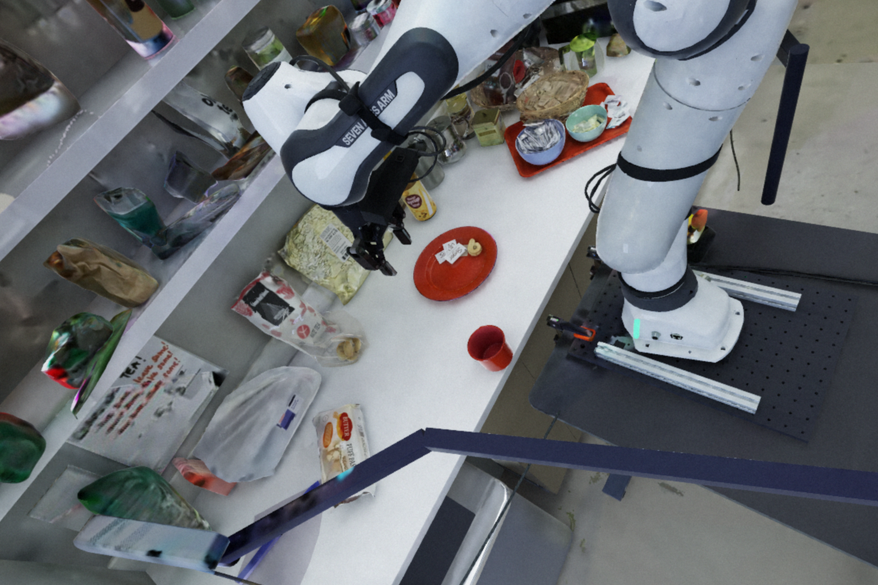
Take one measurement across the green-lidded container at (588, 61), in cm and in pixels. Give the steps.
Actual span ≈ 14.3 cm
Edges: (560, 66), (605, 59)
Span in the image = √((605 - 560)² + (66 - 59)²) = 46 px
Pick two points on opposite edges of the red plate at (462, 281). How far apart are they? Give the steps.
Actual span ≈ 25.9 cm
Edges: (423, 295), (487, 231)
Span in the image = √((487 - 423)² + (295 - 231)²) = 91 px
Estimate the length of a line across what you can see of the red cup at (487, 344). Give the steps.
Actual span ≈ 11.3 cm
Edges: (474, 331), (508, 365)
Span in the image = √((508 - 474)² + (365 - 331)²) = 48 px
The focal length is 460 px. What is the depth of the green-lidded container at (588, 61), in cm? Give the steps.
Depth = focal length × actual span / span in the image = 460 × 14.3 / 46 = 143.0 cm
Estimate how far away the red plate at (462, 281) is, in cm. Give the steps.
Depth = focal length × actual span / span in the image = 460 × 25.9 / 91 = 130.9 cm
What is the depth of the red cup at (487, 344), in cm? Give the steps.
Depth = focal length × actual span / span in the image = 460 × 11.3 / 48 = 108.3 cm
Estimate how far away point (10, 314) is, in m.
0.858
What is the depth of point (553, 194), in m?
1.314
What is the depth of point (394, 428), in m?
1.120
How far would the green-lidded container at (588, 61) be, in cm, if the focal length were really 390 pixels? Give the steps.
Depth = focal length × actual span / span in the image = 390 × 14.3 / 46 = 121.2 cm
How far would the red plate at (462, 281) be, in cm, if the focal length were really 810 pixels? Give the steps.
Depth = focal length × actual span / span in the image = 810 × 25.9 / 91 = 230.5 cm
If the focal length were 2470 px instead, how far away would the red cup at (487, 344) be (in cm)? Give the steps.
Depth = focal length × actual span / span in the image = 2470 × 11.3 / 48 = 581.5 cm
